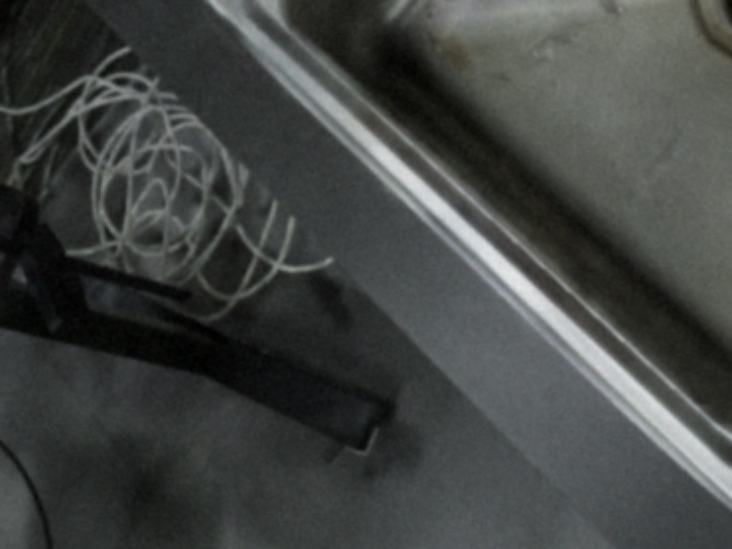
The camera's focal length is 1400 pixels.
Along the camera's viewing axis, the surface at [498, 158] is 0.977 meters out.
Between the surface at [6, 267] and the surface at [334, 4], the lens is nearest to the surface at [334, 4].
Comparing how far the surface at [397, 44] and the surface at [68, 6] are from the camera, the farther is the surface at [68, 6].
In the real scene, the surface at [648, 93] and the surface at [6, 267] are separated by 0.580 meters, point to point.
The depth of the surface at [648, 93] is 0.936 meters.
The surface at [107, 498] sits 2.072 meters from the camera.
